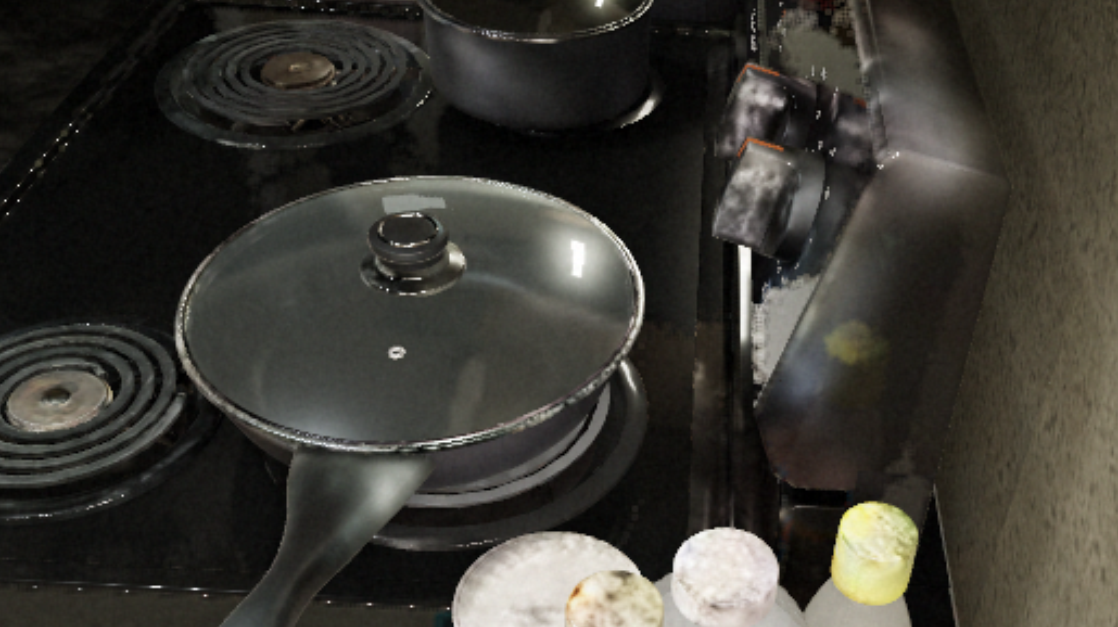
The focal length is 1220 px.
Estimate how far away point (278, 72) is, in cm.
105.8
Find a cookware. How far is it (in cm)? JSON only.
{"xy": [409, 280], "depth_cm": 68.6}
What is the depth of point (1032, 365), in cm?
62.0
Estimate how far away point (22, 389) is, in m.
0.73
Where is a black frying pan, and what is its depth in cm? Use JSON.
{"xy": [315, 534], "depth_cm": 57.2}
